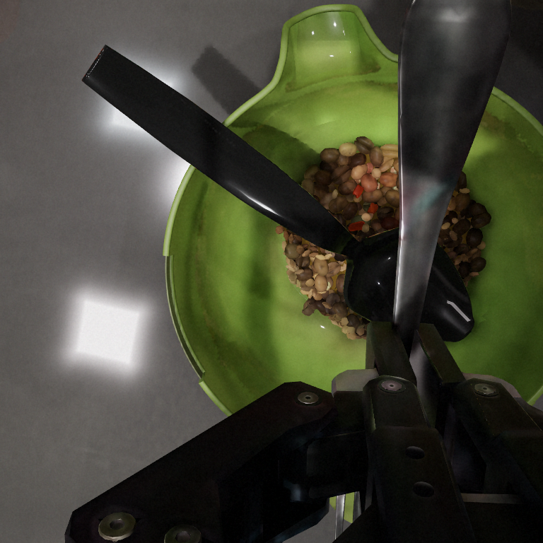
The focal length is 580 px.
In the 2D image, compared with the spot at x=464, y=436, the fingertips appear higher.
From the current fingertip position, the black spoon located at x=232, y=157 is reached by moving 6 centimeters to the left, 5 centimeters up and 9 centimeters forward.
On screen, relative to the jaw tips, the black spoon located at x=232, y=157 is higher.
